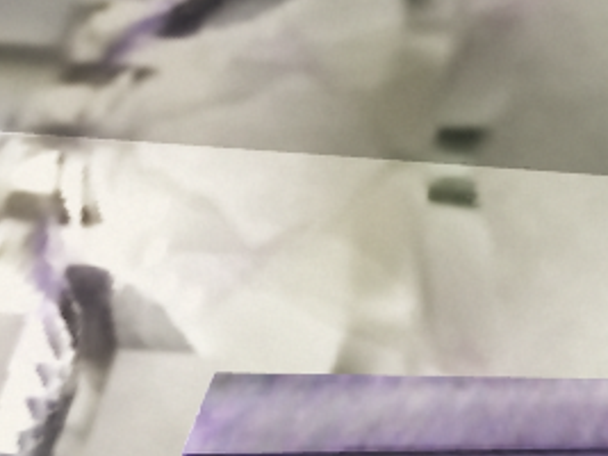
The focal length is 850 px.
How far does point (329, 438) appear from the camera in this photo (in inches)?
3.12

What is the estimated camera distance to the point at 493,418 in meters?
0.08

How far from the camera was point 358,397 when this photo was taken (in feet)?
0.28

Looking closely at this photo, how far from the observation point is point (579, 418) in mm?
77

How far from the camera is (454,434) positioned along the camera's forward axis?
0.254ft

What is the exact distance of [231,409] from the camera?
0.09m

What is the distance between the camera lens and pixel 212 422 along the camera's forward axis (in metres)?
0.08
